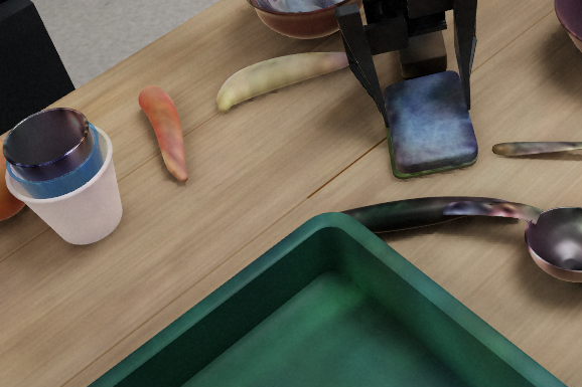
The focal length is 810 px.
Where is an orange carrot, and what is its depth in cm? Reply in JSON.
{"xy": [162, 118], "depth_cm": 80.3}
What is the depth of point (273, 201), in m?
0.74
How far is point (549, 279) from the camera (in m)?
0.64
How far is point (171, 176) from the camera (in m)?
0.78
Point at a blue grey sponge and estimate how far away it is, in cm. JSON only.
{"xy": [412, 107], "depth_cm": 77.5}
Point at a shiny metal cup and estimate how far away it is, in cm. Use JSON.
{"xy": [68, 141], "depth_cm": 72.8}
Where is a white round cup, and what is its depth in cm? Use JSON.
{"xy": [91, 201], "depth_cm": 69.5}
